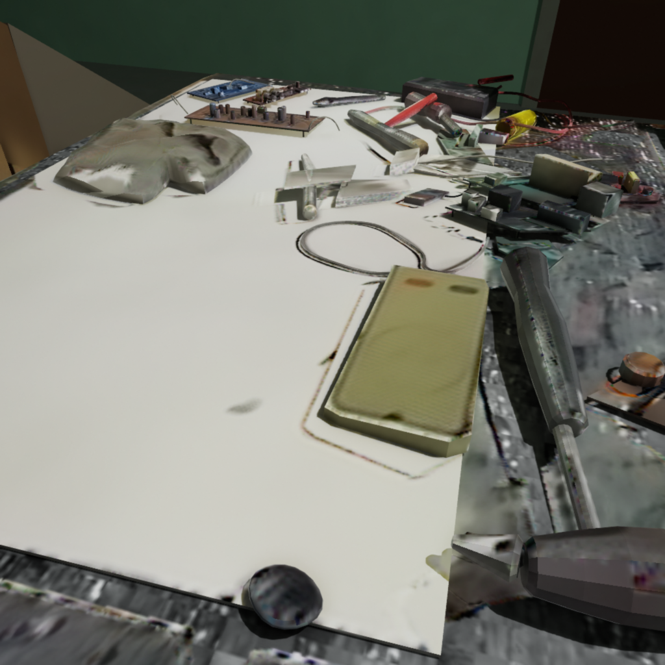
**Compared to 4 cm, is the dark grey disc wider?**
no

